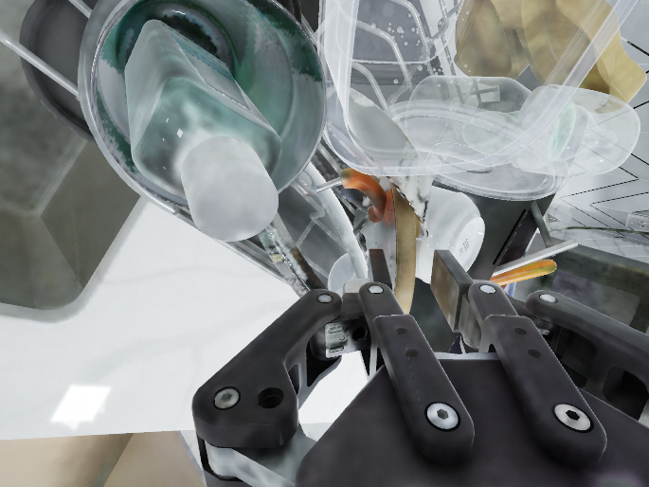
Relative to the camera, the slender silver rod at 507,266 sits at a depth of three hundred thirty millimetres.
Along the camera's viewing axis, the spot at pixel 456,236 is two hundred fifty-seven millimetres out.
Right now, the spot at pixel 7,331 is two hundred forty-three millimetres from the gripper tips.
